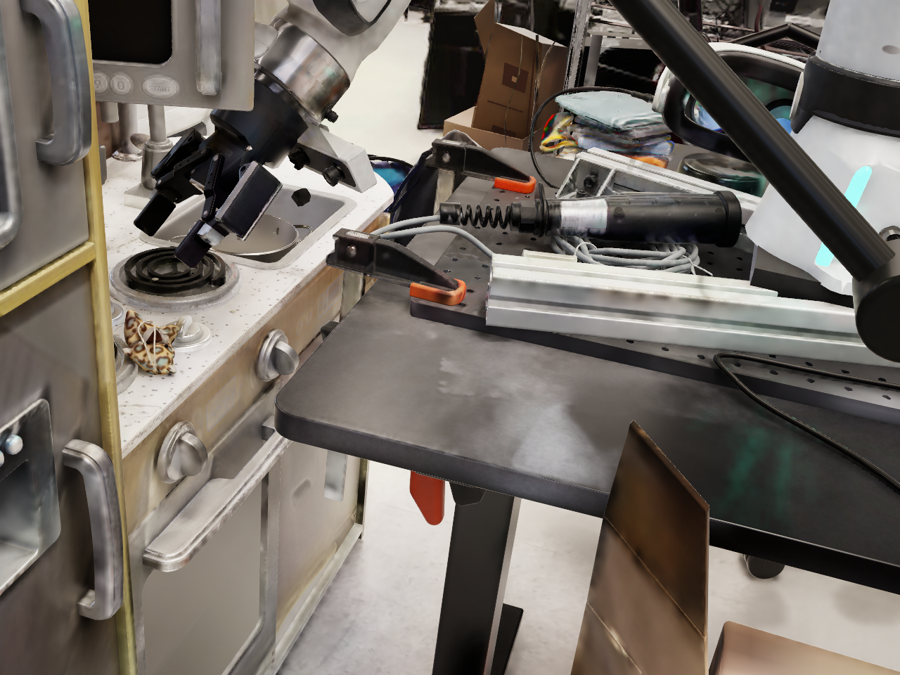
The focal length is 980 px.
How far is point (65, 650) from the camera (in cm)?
77.4
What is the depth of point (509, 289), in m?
0.683
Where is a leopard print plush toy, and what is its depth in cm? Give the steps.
Position in the image: (156, 348)
Opposite edges: (148, 373), (152, 320)
Span in the image = √((152 − 148)² + (373 − 320)²) = 53 px
Physical span ≈ 4.7 cm
Distance from the camera = focal length × physical span ÷ span in the image = 980 × 4.7 ÷ 53 = 86.9 cm
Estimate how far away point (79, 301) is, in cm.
68.3
